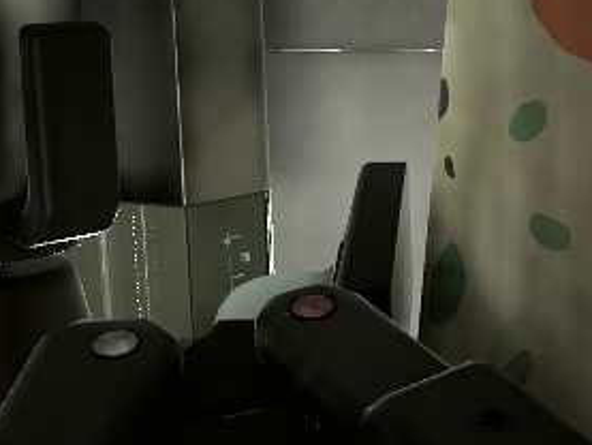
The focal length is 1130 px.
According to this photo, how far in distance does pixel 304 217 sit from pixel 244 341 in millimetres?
654

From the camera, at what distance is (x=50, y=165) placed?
581mm

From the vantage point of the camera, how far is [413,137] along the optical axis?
0.706 metres

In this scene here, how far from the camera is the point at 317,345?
0.108m

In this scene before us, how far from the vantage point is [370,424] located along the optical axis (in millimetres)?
95

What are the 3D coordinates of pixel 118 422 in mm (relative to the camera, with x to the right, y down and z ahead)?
(-15, 17, 102)

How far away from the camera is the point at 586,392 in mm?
110

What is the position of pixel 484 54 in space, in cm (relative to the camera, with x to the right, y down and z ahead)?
(2.0, -1.8, 12.2)

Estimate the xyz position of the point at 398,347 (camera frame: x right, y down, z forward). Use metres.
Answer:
(0.010, 0.012, 0.106)

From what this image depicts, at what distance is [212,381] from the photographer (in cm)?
11.4

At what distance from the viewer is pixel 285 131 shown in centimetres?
77.3

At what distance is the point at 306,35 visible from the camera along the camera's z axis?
727mm

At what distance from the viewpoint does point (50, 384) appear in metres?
0.107
